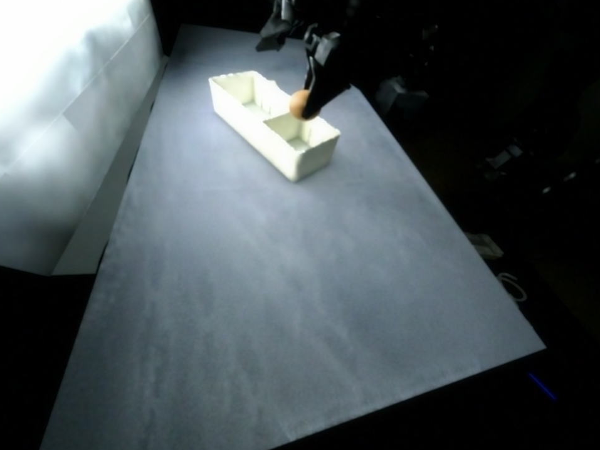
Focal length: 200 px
Pixel (x=568, y=375) or the cream tray seen at (x=236, y=91): which one is farther away from the camera?
(A) pixel (x=568, y=375)
(B) the cream tray seen at (x=236, y=91)
Answer: (A) pixel (x=568, y=375)
How long would a straight line from the cream tray seen at (x=236, y=91) to pixel (x=150, y=145) be?
(A) 1097 mm
(B) 510 mm
(C) 110 mm
(D) 237 mm
Answer: (D) 237 mm
What distance separates pixel (x=150, y=145) from the camera?
(A) 239 mm
(B) 368 mm
Answer: (B) 368 mm
Checking: how far is pixel (x=436, y=418) from my camera right now?
(A) 617 mm
(B) 1262 mm
Answer: (A) 617 mm
checking depth order, pixel (x=360, y=327) or pixel (x=291, y=151) nearer the camera?
(A) pixel (x=291, y=151)
(B) pixel (x=360, y=327)
Answer: (B) pixel (x=360, y=327)
